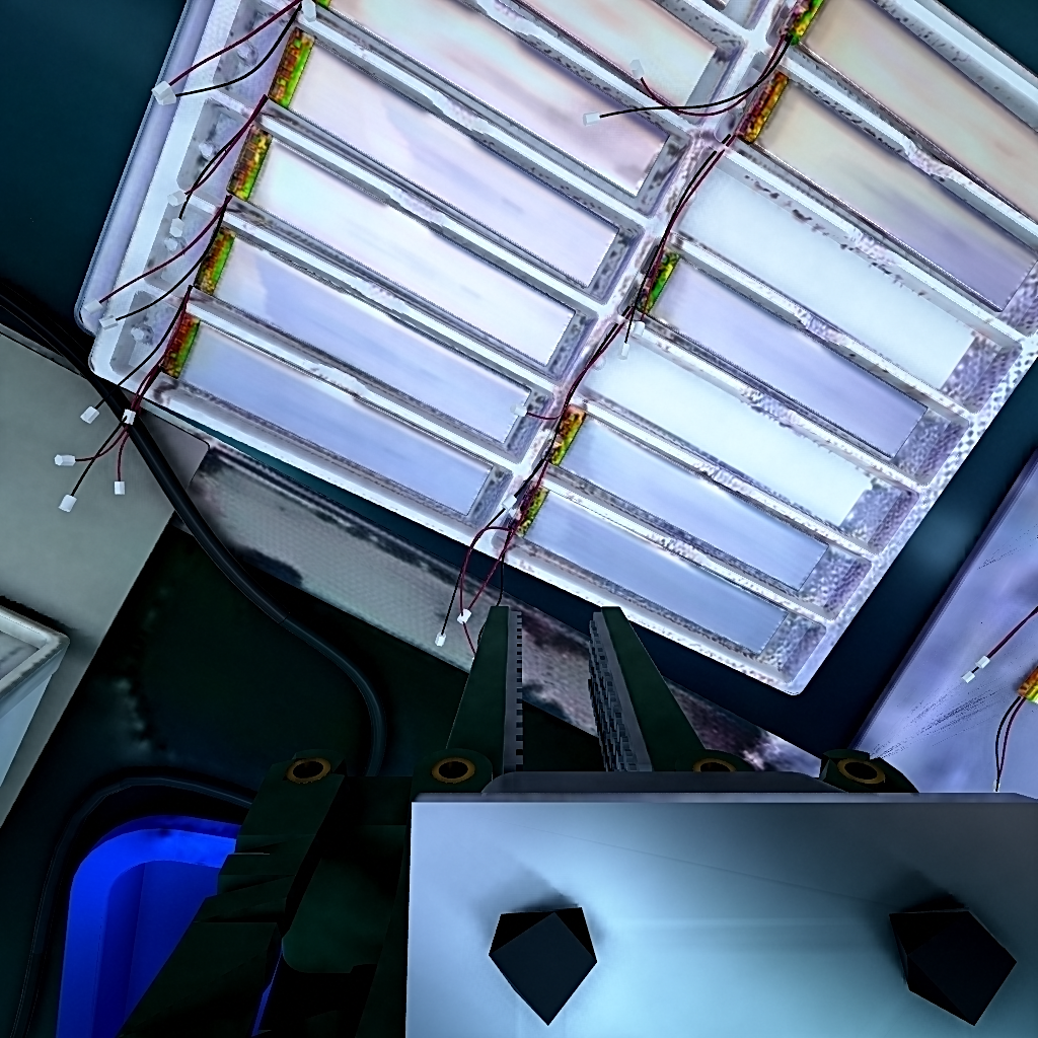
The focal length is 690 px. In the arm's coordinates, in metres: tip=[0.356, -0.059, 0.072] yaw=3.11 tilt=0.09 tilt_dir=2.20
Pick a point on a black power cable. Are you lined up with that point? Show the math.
Black power cable: pixel (141, 432)
Going straight down, the gripper lands at: (526, 519)
Gap right in the picture ≈ -0.147 m
Gap up in the picture ≈ 0.036 m
Picture right, in the arm's axes = (cos(yaw), sin(yaw)) = (cos(3.11), sin(3.11)) = (-1.000, 0.032)
Picture up, in the arm's axes = (-sin(yaw), cos(yaw)) = (-0.032, -1.000)
Move = gap right × picture right + gap up × picture up = -0.147 × (-1.000, 0.032) + 0.036 × (-0.032, -1.000) = (0.146, -0.041) m
Goal = tip + move = (0.356, -0.059) + (0.146, -0.041) = (0.502, -0.100) m
Length of the move = √(0.146² + (-0.041)²) = 0.152 m
Lined up (within 0.02 m)? 0.152 ≥ 0.02, so no
